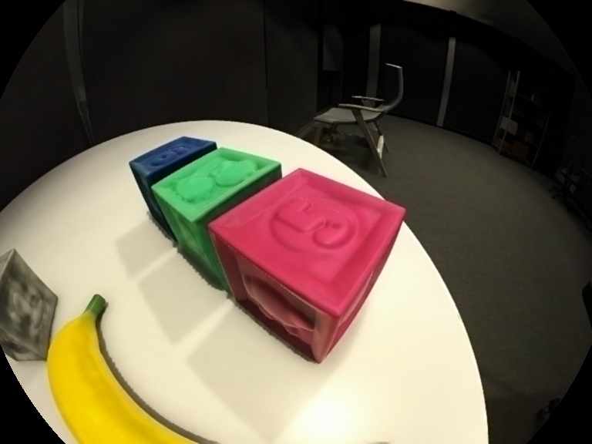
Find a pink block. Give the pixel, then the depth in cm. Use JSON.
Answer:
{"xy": [317, 223], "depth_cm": 7.6}

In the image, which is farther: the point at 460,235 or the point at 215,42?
the point at 460,235

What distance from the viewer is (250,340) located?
0.09 meters

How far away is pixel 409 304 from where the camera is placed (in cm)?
10.4

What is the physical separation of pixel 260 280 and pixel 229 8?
1686 millimetres

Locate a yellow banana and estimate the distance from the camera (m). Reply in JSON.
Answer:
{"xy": [82, 337], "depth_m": 0.061}

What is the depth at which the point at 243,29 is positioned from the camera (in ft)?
3.69

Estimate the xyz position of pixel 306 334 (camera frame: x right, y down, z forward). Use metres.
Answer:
(0.004, 0.043, 0.078)

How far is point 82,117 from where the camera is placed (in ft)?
1.65

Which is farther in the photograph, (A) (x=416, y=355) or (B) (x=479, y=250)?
(B) (x=479, y=250)

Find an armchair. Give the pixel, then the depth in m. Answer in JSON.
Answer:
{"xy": [382, 112], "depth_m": 1.450}

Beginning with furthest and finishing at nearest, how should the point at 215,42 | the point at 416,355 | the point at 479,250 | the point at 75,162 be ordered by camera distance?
1. the point at 479,250
2. the point at 215,42
3. the point at 75,162
4. the point at 416,355

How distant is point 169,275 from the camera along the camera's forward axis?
0.12 meters

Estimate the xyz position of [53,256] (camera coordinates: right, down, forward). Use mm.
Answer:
(-242, 34, 122)

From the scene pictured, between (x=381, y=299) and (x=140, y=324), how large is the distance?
13.5 cm

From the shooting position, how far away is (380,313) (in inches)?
4.00

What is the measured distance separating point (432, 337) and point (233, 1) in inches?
70.84

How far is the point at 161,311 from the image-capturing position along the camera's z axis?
0.10 m

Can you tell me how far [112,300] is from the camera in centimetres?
10.1

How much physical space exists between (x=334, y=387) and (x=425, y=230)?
1.42 meters
